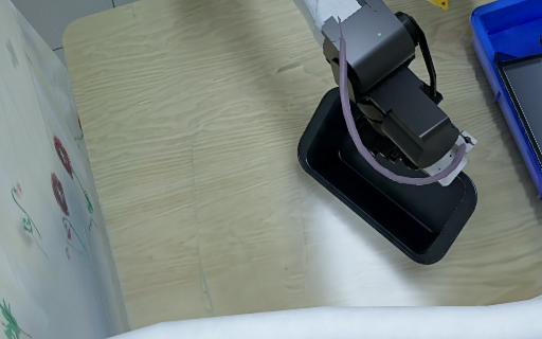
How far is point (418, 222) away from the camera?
1.075m

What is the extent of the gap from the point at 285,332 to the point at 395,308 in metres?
0.019

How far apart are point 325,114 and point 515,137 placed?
28.4 cm

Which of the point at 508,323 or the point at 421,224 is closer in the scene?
the point at 508,323

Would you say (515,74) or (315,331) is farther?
(515,74)

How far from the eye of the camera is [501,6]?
112.3cm

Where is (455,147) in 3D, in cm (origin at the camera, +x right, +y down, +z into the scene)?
(20.9, -2.5, 92.7)

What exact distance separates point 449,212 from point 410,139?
0.250m

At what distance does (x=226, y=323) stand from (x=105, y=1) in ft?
6.654

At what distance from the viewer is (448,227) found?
99.5 centimetres

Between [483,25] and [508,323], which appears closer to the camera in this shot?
[508,323]

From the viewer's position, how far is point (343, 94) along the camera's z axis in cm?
78.3

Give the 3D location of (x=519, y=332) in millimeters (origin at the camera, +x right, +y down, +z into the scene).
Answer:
(40, 26, 132)

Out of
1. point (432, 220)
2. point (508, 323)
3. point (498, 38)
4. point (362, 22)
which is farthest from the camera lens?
point (498, 38)

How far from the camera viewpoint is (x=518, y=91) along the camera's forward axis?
1076 mm

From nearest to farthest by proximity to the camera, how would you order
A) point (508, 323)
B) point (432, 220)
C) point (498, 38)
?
point (508, 323)
point (432, 220)
point (498, 38)

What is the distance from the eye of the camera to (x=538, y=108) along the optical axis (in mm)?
1064

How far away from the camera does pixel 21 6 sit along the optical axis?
2079 millimetres

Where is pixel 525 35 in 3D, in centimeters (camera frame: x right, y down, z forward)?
(37.4, -19.7, 120.2)

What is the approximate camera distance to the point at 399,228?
1.057 m

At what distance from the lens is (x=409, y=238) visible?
1044 mm

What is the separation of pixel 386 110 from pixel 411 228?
28.0cm
